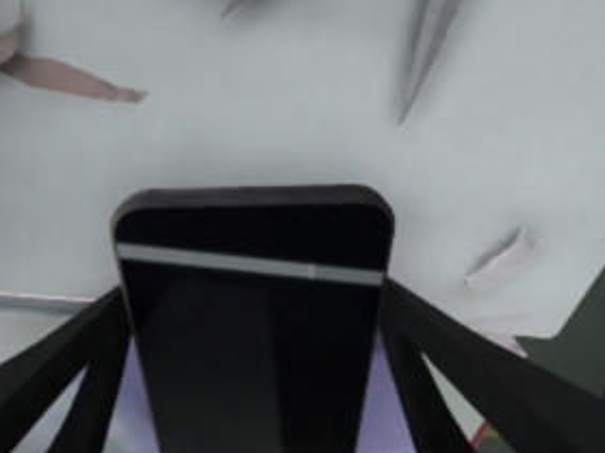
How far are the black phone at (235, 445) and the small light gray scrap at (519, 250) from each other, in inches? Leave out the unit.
5.1
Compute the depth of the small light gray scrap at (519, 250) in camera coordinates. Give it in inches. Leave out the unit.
5.4
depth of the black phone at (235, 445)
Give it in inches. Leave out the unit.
5.3
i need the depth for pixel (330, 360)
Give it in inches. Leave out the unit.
4.6
